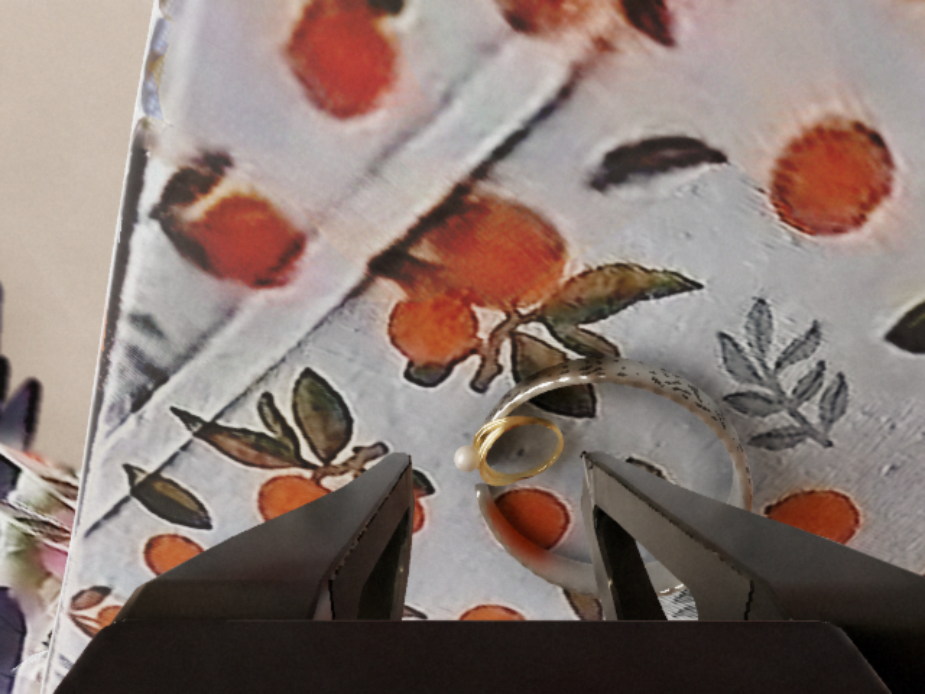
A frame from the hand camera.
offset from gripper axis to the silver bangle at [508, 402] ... right: 3 mm; up: 14 mm
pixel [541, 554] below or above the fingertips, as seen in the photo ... below
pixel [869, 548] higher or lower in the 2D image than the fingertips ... lower
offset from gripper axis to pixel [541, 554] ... right: 13 mm; down: 34 mm
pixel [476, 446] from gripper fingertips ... 10 mm
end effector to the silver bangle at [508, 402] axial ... 9 mm
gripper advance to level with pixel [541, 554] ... 14 mm
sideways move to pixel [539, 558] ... right: 13 mm
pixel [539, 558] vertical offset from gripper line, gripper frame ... down: 34 mm
